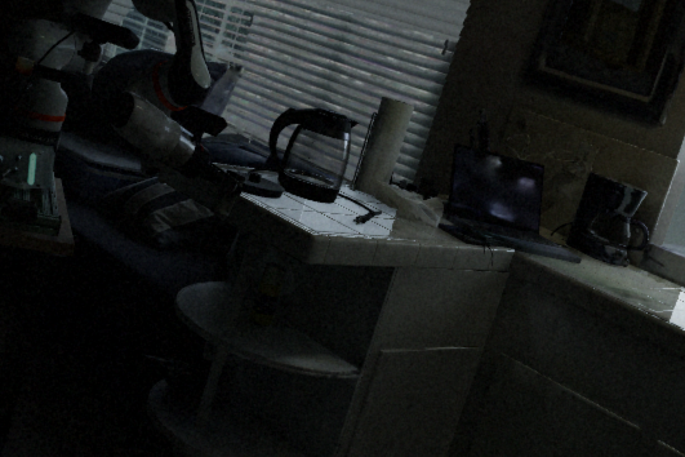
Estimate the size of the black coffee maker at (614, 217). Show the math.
Physical size ≈ 24.8 cm
Opposite edges: (600, 260), (627, 183)
Size in pixels = √((627 - 600)² + (260 - 183)²) = 82 px
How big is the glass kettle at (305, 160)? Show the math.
Physical size ≈ 23.1 cm
Opposite edges: (297, 196), (319, 107)
Size in pixels = √((319 - 297)² + (196 - 107)²) = 92 px
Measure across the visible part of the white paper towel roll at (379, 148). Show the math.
Physical size ≈ 28.8 cm
Opposite edges: (363, 194), (398, 100)
Size in pixels = √((398 - 363)² + (194 - 100)²) = 100 px
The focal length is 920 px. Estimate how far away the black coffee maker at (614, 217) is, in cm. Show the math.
Distance from the camera = focal length × physical size / size in pixels = 920 × 24.8 / 82 = 278.2 cm
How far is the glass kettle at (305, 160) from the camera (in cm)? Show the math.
Distance from the camera = focal length × physical size / size in pixels = 920 × 23.1 / 92 = 231.0 cm
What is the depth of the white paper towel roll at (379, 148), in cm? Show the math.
Distance from the camera = focal length × physical size / size in pixels = 920 × 28.8 / 100 = 265.0 cm
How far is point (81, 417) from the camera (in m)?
2.821
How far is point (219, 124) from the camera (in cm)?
190.1
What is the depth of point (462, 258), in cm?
233.8
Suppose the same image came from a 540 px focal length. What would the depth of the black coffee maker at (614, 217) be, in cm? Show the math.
Distance from the camera = focal length × physical size / size in pixels = 540 × 24.8 / 82 = 163.3 cm
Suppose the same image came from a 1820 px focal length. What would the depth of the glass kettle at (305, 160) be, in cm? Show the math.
Distance from the camera = focal length × physical size / size in pixels = 1820 × 23.1 / 92 = 457.0 cm
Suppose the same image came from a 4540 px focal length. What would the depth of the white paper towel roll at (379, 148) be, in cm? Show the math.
Distance from the camera = focal length × physical size / size in pixels = 4540 × 28.8 / 100 = 1307.5 cm
